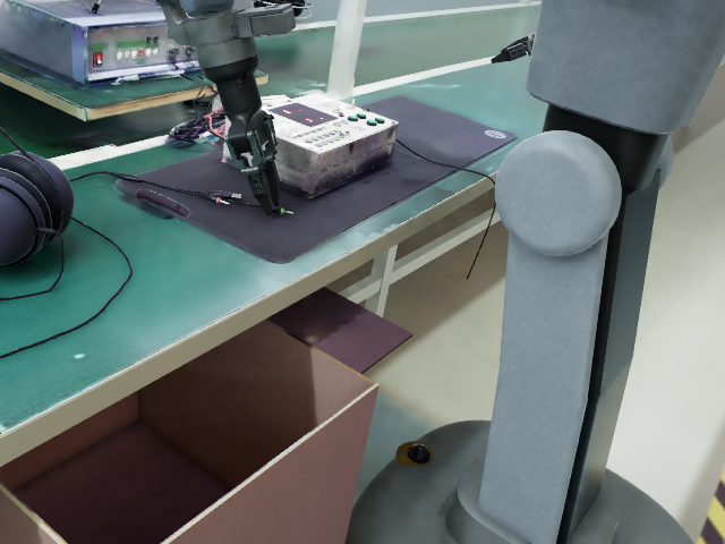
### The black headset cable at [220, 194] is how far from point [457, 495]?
567 millimetres

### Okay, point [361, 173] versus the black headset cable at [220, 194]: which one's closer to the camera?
the black headset cable at [220, 194]

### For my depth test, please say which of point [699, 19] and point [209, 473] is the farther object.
point [209, 473]

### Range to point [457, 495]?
1107 millimetres

